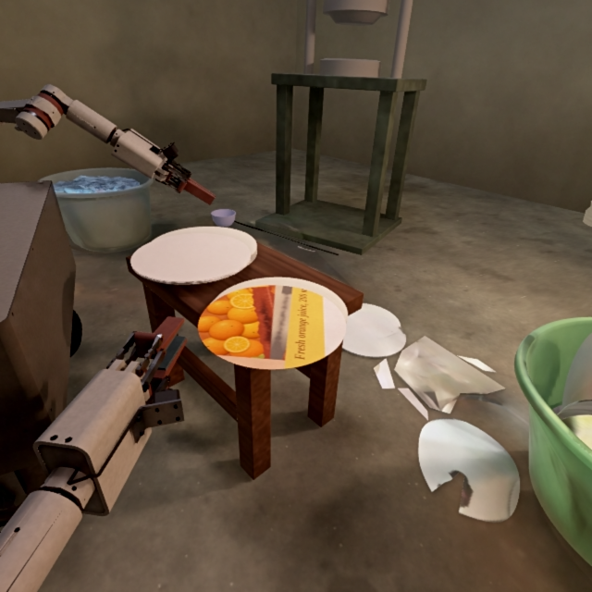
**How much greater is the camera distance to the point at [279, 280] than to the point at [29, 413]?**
23.9 cm

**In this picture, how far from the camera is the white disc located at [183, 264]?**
64.8 cm

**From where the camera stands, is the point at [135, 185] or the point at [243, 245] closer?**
The point at [243, 245]

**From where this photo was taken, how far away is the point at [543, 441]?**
53.3 cm

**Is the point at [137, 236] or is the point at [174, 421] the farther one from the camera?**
The point at [137, 236]

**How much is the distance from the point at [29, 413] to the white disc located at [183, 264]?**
31.1 cm

